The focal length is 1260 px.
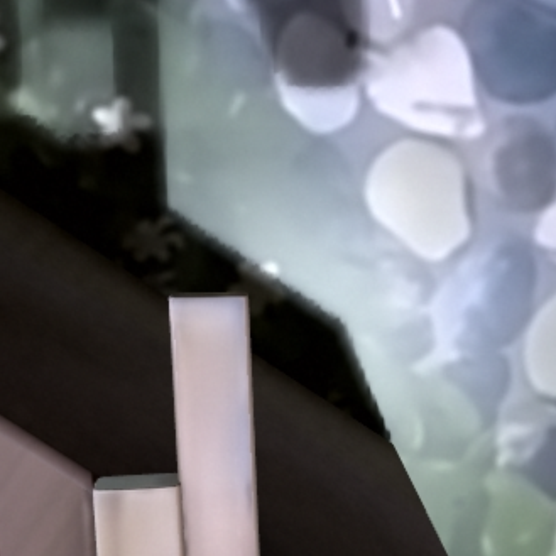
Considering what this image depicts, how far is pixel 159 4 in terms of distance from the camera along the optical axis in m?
0.504

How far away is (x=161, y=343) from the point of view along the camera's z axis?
43.6cm

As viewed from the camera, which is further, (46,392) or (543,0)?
(543,0)

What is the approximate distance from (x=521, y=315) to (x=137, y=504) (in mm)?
298

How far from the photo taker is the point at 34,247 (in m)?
0.449

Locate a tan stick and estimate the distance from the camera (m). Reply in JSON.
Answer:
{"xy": [154, 553], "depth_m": 0.270}

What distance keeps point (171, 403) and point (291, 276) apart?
16.1 cm

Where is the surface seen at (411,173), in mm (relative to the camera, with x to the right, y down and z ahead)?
(55, -43, 521)

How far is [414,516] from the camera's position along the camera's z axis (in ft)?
1.441

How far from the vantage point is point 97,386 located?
34.1cm

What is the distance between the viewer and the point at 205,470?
0.270 m

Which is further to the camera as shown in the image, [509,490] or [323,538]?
[509,490]

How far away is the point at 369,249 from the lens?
20.67 inches

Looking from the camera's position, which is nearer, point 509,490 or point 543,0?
point 543,0

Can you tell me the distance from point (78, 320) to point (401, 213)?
17.7cm

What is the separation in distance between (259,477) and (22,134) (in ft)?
0.700

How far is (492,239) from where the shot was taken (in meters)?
0.527

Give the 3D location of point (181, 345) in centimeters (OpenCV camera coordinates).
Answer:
(-2.0, 1.4, 26.5)
